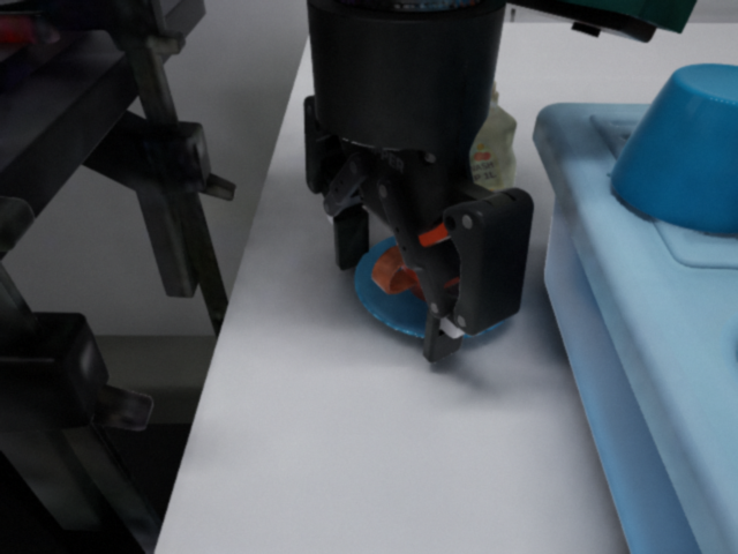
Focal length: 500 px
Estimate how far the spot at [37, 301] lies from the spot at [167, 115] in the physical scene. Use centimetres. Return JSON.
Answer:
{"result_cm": 111.8}
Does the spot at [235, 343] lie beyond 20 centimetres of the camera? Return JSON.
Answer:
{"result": true}
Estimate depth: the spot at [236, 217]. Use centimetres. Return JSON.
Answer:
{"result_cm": 103.7}
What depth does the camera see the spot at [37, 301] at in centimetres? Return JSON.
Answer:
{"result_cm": 119.9}
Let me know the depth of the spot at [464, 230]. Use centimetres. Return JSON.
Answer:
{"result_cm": 18.7}
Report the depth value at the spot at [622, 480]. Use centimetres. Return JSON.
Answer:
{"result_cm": 19.2}
